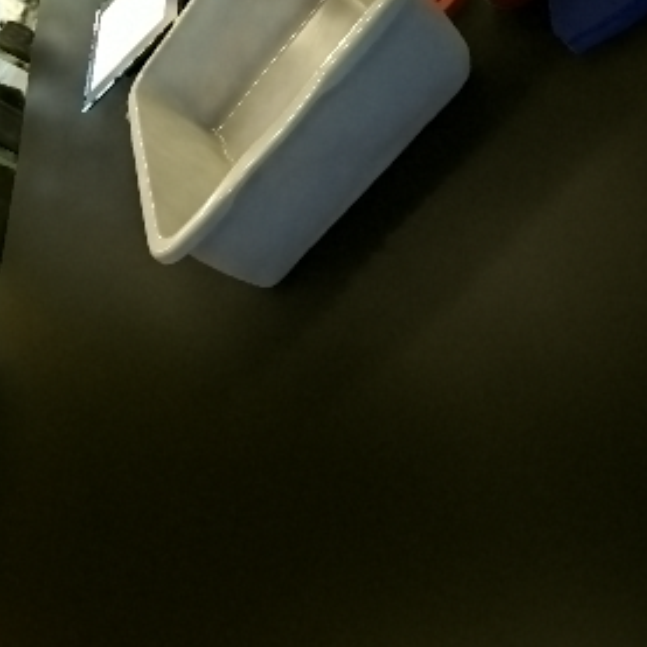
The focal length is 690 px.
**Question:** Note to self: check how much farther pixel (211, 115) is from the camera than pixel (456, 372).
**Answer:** 14.0 inches

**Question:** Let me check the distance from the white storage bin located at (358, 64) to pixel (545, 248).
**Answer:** 6.2 inches

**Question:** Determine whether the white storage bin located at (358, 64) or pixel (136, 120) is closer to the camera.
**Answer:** the white storage bin located at (358, 64)

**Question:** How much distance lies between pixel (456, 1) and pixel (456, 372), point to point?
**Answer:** 11.6 inches

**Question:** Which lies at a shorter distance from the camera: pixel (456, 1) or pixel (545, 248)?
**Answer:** pixel (545, 248)

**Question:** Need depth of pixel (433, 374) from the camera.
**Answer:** 15.9 inches

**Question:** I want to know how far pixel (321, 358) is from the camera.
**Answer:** 18.8 inches

